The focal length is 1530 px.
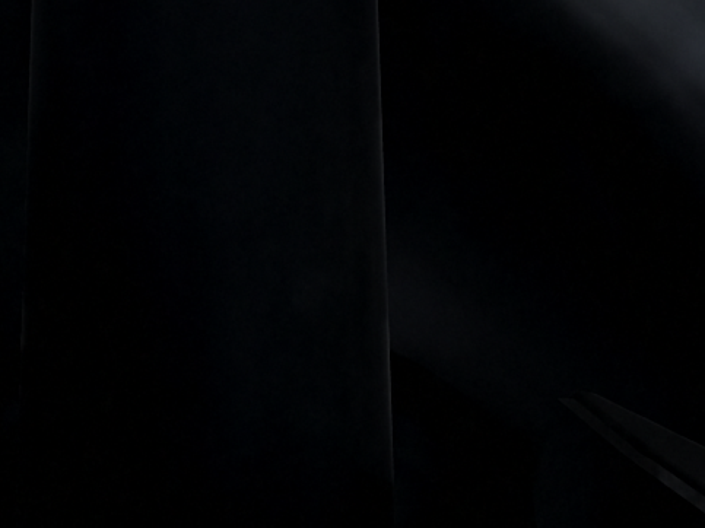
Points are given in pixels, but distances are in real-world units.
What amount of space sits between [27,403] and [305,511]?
0.070 ft

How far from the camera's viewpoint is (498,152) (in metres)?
0.128

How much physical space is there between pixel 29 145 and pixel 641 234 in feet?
0.156

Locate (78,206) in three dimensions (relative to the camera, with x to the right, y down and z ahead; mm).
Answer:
(-19, -4, 102)

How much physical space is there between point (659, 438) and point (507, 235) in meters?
0.050

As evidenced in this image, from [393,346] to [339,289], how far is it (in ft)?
0.396

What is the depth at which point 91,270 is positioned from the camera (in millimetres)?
101

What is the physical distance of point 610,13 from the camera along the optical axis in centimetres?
10.9

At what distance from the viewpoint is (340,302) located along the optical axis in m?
0.103

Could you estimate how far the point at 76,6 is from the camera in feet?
0.349

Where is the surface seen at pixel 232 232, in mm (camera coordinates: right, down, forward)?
(-8, -2, 100)

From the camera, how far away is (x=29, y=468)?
0.102 m

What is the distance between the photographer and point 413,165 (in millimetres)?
139

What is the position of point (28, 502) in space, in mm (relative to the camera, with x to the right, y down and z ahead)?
(-22, 16, 102)

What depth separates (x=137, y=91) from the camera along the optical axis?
0.102 meters

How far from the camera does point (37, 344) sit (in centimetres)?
10.4
